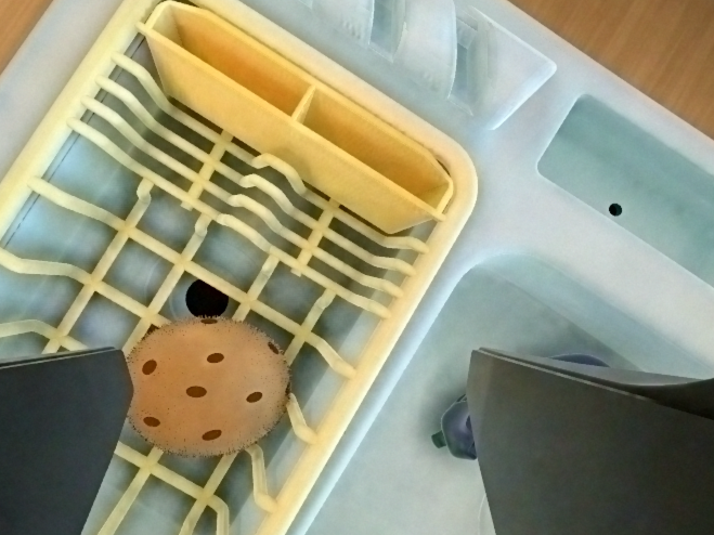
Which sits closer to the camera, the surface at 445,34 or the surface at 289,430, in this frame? In the comparison between the surface at 445,34 and the surface at 289,430, the closer to the camera is the surface at 445,34.
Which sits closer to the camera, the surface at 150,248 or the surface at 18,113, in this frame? In the comparison between the surface at 150,248 and the surface at 18,113, the closer to the camera is the surface at 18,113.
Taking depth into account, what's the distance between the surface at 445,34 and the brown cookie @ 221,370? The distance of the surface at 445,34 from the brown cookie @ 221,370 is about 13.5 centimetres.
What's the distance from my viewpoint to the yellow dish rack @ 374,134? Relative to the camera, the yellow dish rack @ 374,134 sits at a depth of 22.6 centimetres.
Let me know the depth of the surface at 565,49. From the viewpoint of this photo, the surface at 565,49 is 23.3 centimetres away.
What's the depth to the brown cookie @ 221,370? Along the camera's viewing axis, the brown cookie @ 221,370 is 23.5 centimetres out.
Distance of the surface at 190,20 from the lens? Measured from the camera, the surface at 190,20 is 21.7 centimetres away.
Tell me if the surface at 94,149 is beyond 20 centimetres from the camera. yes
